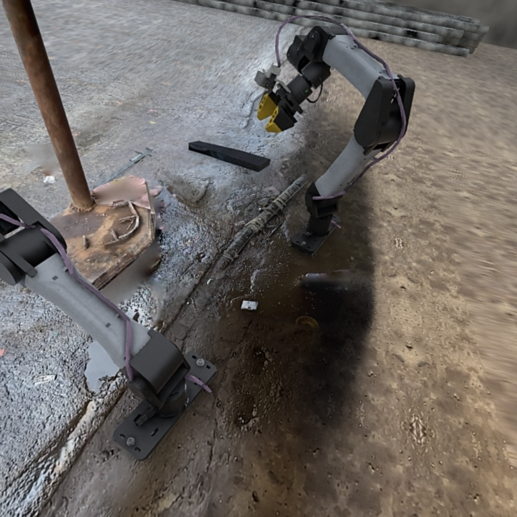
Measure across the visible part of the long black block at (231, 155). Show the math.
Real size ≈ 30.4 cm
Endpoints: (188, 142), (267, 166)
Size in pixels = √((267 - 188)² + (166 - 142)²) = 83 px
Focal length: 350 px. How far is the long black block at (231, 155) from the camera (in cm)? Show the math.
Distance = focal length · real size / size in pixels = 350 · 30.4 / 83 = 128.2 cm
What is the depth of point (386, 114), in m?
0.684
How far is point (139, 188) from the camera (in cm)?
94.7
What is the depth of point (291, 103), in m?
0.856
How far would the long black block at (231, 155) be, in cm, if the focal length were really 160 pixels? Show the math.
Distance = focal length · real size / size in pixels = 160 · 30.4 / 83 = 58.6 cm
